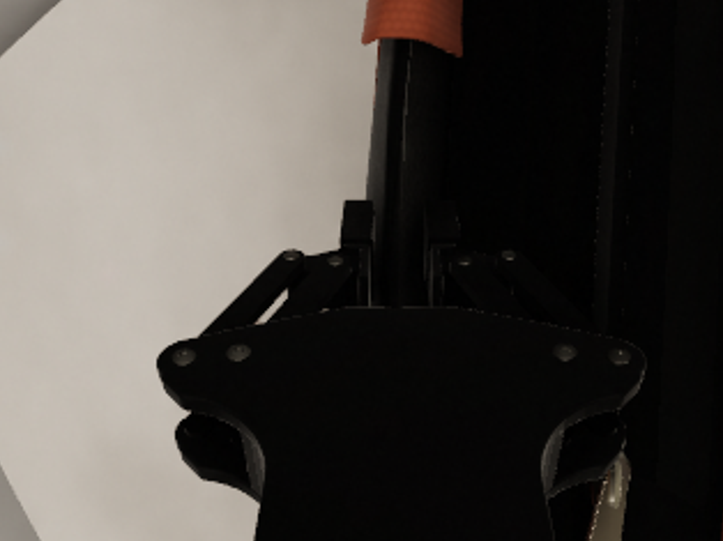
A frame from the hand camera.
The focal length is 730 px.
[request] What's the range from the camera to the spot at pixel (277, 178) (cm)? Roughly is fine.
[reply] 37 cm
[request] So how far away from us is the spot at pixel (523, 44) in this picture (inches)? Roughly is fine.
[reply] 7 in
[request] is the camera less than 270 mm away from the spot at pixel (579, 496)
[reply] Yes
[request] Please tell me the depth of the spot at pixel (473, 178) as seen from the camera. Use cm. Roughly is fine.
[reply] 20 cm
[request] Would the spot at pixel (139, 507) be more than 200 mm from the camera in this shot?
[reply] Yes
